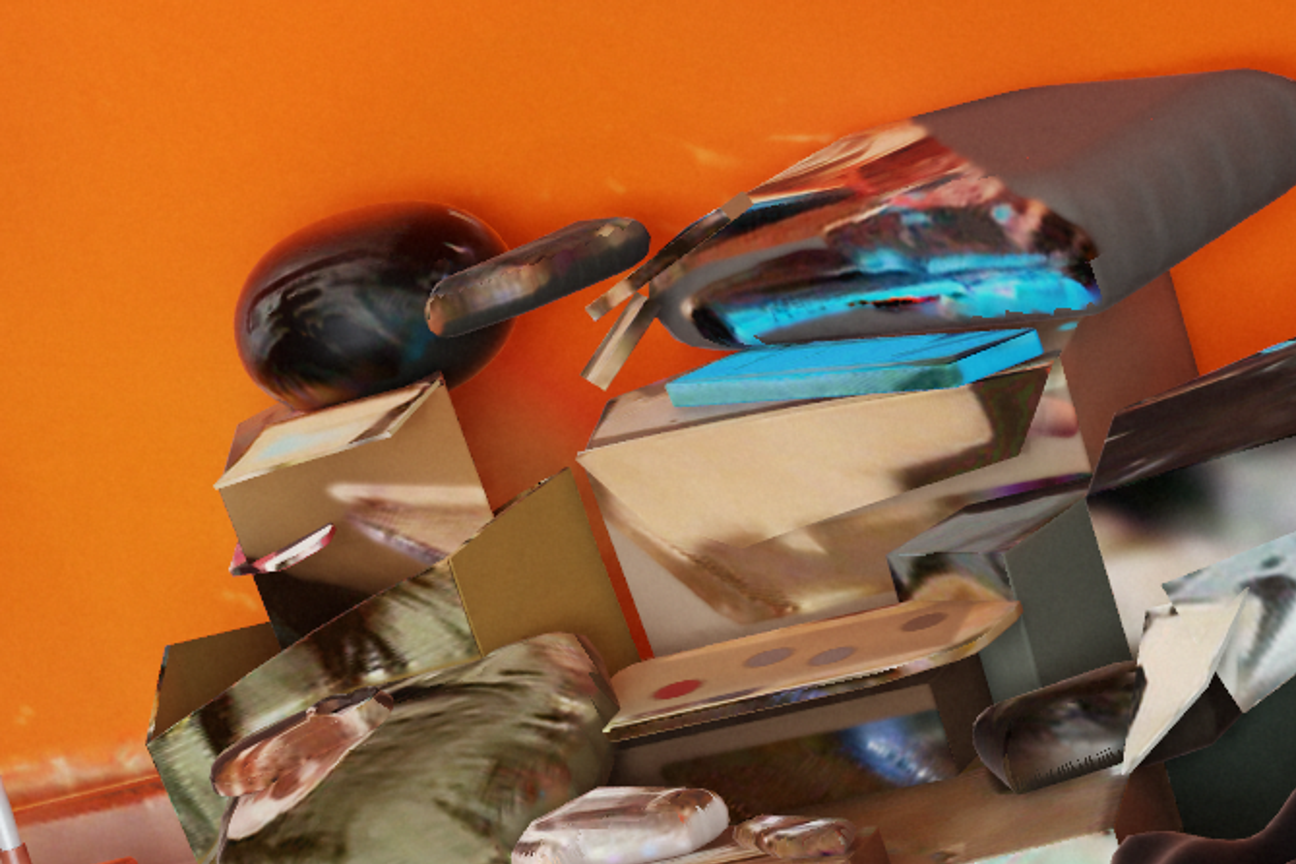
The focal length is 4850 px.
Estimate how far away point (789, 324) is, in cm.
408.4
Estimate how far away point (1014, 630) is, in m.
3.89
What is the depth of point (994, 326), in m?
4.04
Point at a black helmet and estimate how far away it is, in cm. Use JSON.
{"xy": [326, 316], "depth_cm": 409.3}
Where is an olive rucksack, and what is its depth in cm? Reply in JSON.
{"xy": [465, 744], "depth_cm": 388.7}
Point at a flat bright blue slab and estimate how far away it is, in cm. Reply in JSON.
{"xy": [866, 376], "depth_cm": 396.7}
